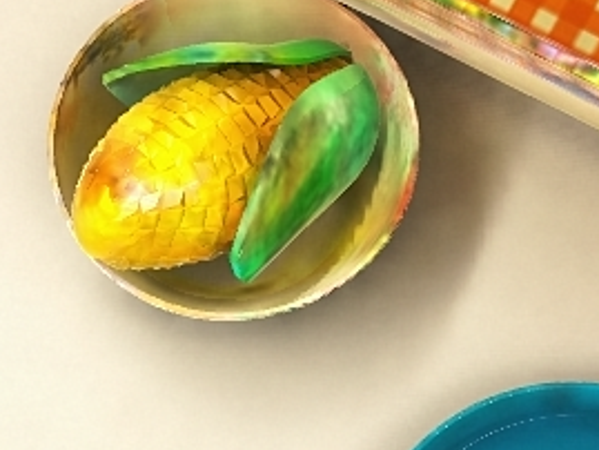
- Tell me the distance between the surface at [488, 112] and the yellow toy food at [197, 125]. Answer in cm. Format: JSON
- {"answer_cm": 8.9}
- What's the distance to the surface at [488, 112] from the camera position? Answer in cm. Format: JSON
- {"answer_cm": 96.9}
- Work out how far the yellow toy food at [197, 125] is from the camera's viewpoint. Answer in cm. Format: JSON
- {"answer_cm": 91.1}
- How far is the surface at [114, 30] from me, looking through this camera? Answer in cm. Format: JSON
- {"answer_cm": 93.5}
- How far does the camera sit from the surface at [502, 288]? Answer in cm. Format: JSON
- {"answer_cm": 95.6}
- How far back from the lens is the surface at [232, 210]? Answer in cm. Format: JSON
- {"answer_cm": 91.0}
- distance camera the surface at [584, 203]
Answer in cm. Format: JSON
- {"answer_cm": 96.3}
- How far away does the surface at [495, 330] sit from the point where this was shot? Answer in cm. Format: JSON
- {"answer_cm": 95.3}
